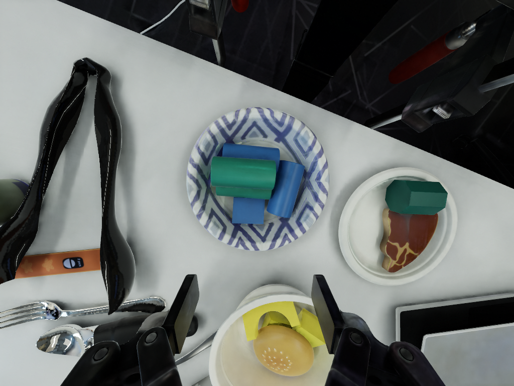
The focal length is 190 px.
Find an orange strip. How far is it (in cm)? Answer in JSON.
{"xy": [85, 257], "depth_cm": 22.4}
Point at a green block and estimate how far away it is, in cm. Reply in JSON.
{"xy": [397, 192], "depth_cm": 21.5}
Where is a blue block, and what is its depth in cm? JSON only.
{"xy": [289, 181], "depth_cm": 19.6}
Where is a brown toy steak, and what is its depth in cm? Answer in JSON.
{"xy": [406, 229], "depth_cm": 23.1}
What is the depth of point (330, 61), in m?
0.286
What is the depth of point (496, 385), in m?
0.239
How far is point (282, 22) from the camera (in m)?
0.896
